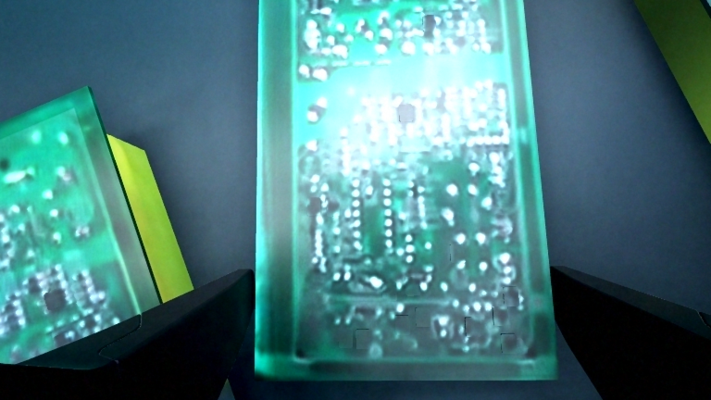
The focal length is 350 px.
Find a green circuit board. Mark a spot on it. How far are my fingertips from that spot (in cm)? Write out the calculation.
Where the fingertips would meet: at (397, 284), depth ≈ 10.6 cm
Green circuit board: at (391, 190), depth ≈ 10.4 cm
Forward = object depth − fingertip depth = 10.4 − 10.6 = -0.2 cm
Right of the fingertips ≈ -0.2 cm
Down from the fingertips ≈ -2.8 cm
Distance = √(forward² + right² + down²) = √((-0.2)² + (-0.2)² + (-2.8)²) = 2.8 cm
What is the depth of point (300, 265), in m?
0.10
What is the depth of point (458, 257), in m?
0.10
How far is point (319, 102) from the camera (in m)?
0.11
